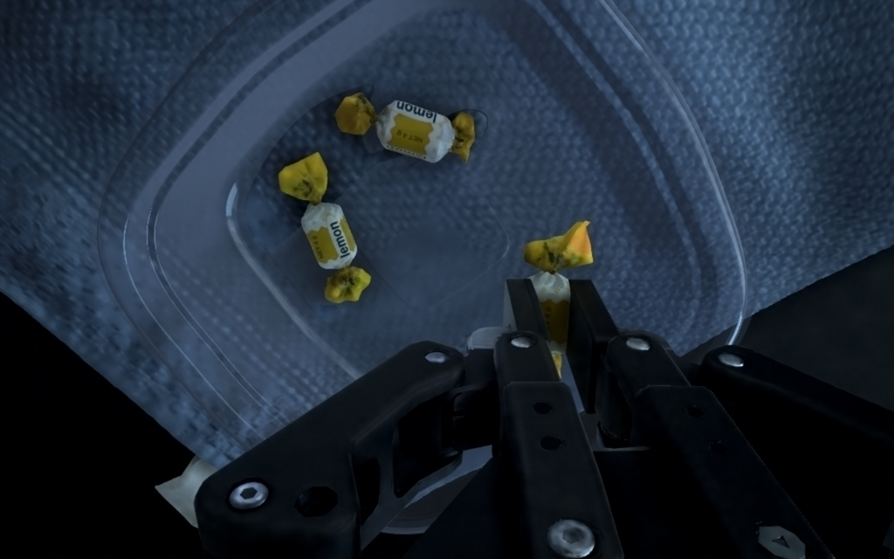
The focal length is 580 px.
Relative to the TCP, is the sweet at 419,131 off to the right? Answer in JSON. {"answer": false}
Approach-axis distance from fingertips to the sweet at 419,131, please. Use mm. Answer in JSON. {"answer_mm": 45}
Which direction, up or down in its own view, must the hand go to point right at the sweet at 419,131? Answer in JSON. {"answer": "up"}
